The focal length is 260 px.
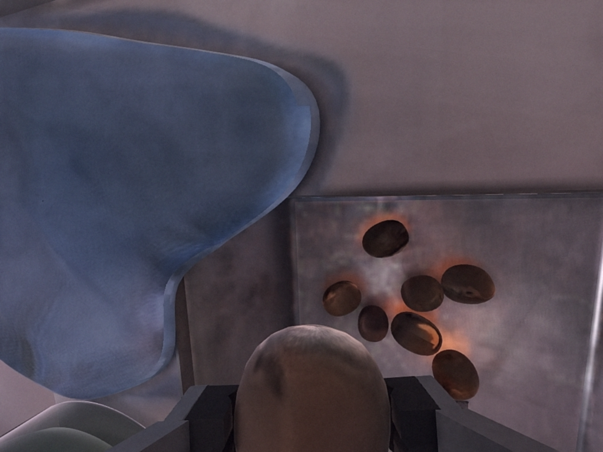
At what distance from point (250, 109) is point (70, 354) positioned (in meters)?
0.17

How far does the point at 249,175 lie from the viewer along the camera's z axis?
10.7 centimetres

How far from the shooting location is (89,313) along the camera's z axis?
145mm

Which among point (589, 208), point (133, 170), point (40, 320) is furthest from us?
point (589, 208)

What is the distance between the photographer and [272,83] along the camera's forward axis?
9.5 cm

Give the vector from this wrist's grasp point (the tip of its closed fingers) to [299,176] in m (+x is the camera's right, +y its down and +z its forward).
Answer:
(-0.004, -0.075, 0.030)

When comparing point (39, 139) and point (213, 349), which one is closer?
point (39, 139)

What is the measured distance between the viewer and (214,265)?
0.18m

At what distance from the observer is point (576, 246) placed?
0.877 feet

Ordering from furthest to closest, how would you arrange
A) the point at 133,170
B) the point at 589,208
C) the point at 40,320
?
the point at 589,208
the point at 40,320
the point at 133,170

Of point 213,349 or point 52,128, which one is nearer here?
point 52,128

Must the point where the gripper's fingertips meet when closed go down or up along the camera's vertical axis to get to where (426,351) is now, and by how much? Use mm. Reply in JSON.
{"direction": "down", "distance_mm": 83}

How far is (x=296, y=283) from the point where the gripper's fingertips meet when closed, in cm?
27.5

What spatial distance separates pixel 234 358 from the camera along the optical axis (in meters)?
0.21

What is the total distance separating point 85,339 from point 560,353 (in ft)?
1.43

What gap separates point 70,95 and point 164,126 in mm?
54

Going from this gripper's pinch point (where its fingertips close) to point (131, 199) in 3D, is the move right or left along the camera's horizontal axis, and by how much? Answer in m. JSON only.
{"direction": "left", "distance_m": 0.083}

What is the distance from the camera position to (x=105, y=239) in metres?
0.13

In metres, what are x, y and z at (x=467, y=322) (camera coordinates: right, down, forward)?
(0.196, 0.115, 0.307)

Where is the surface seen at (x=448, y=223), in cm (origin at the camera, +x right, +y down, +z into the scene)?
(16.7, -0.2, 29.5)

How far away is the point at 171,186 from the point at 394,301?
29.4cm

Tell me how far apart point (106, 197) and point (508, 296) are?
1.237 ft

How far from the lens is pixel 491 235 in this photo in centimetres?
28.6

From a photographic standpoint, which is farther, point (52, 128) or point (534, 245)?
point (534, 245)

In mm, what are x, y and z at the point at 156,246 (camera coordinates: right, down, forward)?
(-72, 10, 130)

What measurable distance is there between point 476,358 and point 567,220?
182 millimetres

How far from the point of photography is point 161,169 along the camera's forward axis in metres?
0.12
